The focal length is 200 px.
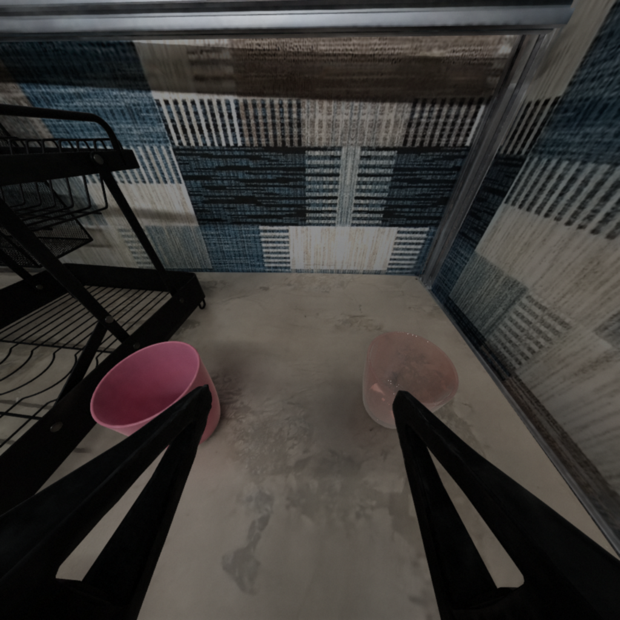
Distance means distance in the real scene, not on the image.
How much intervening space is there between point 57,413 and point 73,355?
0.188 meters

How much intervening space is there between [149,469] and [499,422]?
0.398m

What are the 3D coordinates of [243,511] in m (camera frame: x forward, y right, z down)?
(0.182, -0.061, 0.185)

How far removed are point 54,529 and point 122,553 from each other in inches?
1.71

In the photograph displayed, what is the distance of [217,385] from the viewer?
10.76 inches

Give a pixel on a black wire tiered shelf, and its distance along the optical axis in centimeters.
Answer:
(89, 240), 43.8 centimeters

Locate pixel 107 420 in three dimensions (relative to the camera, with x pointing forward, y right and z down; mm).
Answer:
(155, -158, 86)

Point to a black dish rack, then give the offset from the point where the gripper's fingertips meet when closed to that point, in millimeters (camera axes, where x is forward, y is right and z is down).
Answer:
(23, 457), offset (67, -235, 78)

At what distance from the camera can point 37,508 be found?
0.043 meters

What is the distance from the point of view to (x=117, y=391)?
17.9 cm

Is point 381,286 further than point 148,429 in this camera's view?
Yes

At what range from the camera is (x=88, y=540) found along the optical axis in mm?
169

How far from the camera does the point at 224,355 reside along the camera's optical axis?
0.311 m

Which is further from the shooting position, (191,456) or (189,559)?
(189,559)

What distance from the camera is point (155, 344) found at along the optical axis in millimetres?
197

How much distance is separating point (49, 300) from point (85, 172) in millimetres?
340

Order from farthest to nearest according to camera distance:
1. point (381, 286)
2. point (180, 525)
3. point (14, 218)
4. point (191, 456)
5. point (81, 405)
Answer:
point (381, 286)
point (81, 405)
point (180, 525)
point (14, 218)
point (191, 456)

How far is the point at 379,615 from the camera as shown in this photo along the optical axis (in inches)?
5.64

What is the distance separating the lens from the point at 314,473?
203 mm
